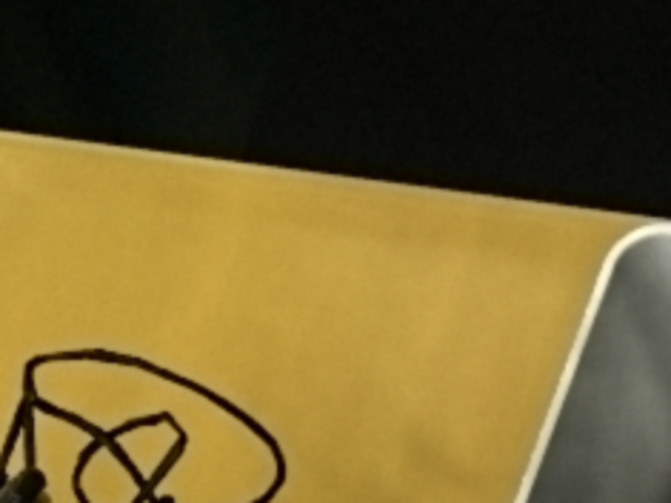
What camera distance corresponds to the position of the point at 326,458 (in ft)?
5.70

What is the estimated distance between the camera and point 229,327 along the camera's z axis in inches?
70.52

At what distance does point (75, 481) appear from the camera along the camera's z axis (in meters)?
1.53

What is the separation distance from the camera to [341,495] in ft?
5.65

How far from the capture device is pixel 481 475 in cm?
170.8

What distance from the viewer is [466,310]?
5.770ft
